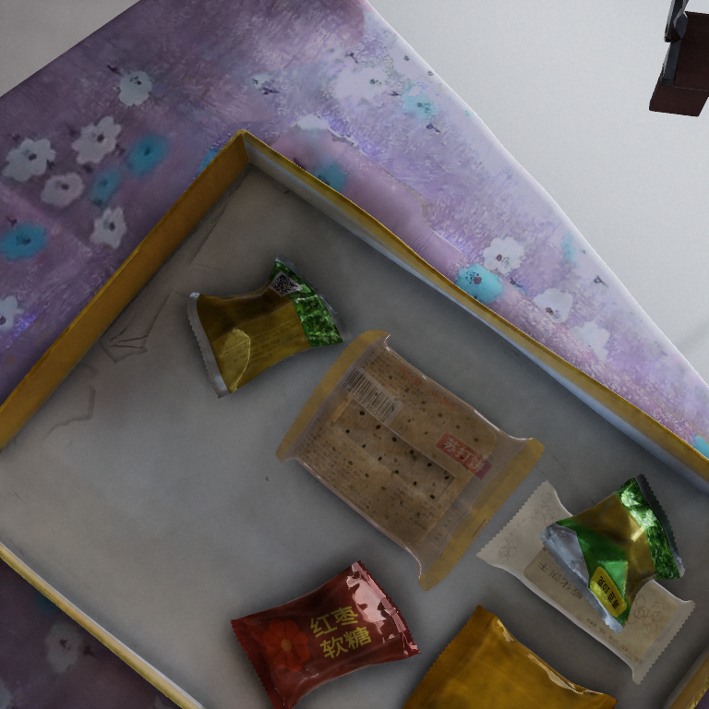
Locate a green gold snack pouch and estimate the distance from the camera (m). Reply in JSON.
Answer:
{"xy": [265, 338], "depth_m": 0.715}

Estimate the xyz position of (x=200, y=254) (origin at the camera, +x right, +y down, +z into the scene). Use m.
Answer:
(-0.075, -0.049, 0.749)

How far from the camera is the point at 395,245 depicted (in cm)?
70.7

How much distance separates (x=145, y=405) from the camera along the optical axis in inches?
28.74

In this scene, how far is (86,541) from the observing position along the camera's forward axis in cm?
71.4

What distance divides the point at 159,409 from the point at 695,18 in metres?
0.31

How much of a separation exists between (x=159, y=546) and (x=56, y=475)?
0.06 m

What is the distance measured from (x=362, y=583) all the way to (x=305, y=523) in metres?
0.04

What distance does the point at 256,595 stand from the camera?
705 millimetres

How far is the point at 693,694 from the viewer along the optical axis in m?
0.66

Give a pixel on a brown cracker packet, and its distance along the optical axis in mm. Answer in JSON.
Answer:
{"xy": [393, 462], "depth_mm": 701}

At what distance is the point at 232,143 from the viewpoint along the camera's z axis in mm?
722

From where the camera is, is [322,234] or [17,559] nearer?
[17,559]

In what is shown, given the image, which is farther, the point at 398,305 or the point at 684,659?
the point at 398,305

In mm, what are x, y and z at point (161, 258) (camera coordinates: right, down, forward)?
(-93, -46, 742)

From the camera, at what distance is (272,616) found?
0.69m

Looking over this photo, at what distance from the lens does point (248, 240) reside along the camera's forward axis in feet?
2.46

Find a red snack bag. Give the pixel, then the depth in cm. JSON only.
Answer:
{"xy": [342, 612], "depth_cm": 68.0}

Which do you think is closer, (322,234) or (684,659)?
(684,659)

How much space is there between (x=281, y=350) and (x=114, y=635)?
152mm
